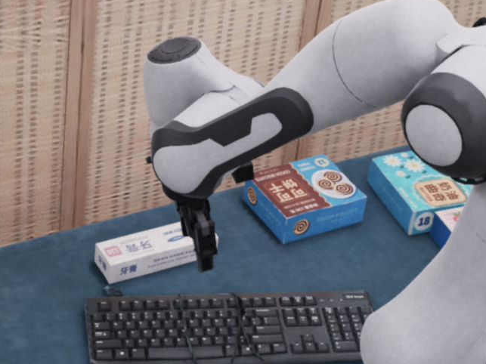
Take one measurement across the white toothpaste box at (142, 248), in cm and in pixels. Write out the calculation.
Actual size ≈ 6.9 cm
Edge pixels: (138, 232), (149, 273)
Apparent size = √((149 - 138)² + (273 - 232)²) = 42 px
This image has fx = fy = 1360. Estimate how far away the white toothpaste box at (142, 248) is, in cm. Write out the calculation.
Depth = focal length · actual size / apparent size = 1360 · 6.9 / 42 = 223.4 cm
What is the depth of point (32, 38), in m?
2.290
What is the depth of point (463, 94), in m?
1.317
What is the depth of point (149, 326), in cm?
202.0
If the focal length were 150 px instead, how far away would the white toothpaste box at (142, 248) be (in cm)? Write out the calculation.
Depth = focal length · actual size / apparent size = 150 · 6.9 / 42 = 24.6 cm
